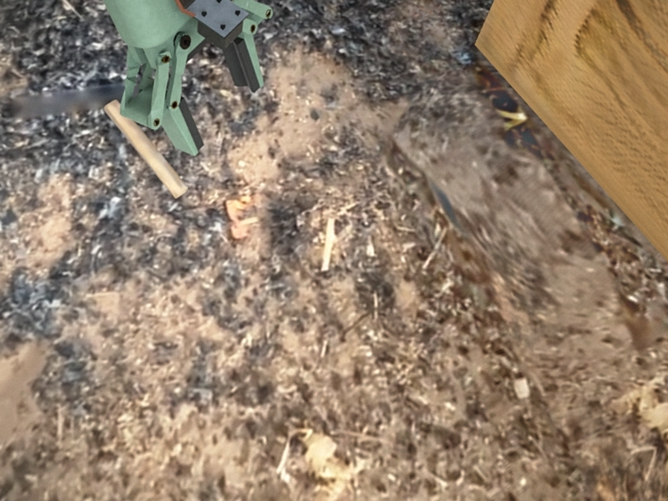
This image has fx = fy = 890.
nearer item, the surface at (237, 72) vs the surface at (561, 130):
The surface at (237, 72)
the wooden stick at (171, 177) depth (from camera):
85.0 cm
the surface at (110, 106) distance from viewpoint:
86.6 cm
range to the surface at (550, 18):
82.6 cm
viewer distance to the surface at (531, 55):
87.9 cm
